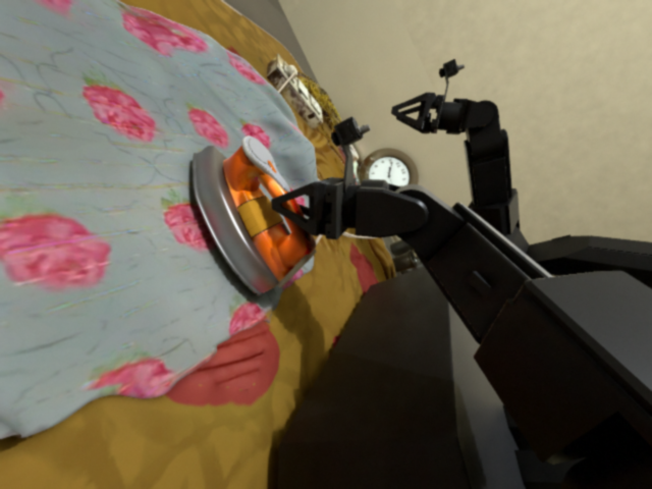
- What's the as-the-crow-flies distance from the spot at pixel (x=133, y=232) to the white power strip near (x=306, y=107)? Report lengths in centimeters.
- 70.7 centimeters
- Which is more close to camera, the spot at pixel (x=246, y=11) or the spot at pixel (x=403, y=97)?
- the spot at pixel (x=246, y=11)
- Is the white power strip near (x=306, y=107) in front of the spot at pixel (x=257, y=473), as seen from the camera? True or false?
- false
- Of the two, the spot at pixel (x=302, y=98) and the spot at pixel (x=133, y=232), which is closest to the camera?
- the spot at pixel (x=133, y=232)
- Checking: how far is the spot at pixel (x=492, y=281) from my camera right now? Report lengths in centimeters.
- 23.6 centimeters
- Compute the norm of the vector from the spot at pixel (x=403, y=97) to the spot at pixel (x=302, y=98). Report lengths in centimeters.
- 52.9 centimeters
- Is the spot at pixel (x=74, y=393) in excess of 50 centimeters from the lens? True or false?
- false
